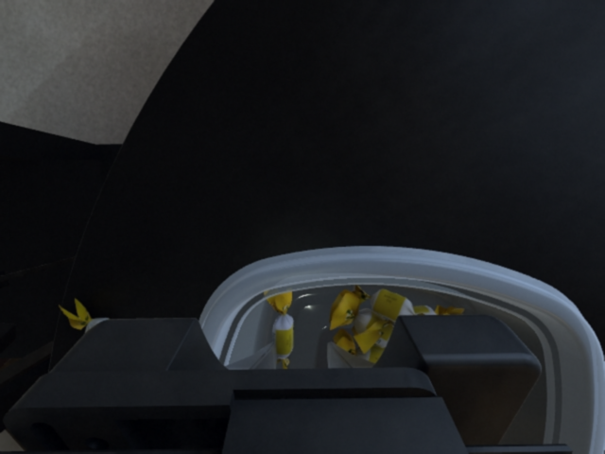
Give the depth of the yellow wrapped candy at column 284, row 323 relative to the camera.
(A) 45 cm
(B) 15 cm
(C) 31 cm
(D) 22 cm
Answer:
(B)
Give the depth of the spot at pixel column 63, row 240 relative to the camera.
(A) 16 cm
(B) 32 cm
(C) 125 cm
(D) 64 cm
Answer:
(D)
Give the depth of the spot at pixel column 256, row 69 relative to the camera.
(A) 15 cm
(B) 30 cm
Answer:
(A)
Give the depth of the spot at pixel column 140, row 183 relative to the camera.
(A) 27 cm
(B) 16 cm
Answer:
(B)
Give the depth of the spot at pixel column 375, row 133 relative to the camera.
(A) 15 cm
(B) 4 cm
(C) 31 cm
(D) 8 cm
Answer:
(A)
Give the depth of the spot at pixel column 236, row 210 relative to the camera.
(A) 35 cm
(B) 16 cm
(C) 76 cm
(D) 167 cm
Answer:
(B)
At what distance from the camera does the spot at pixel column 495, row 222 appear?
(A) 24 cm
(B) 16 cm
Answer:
(B)
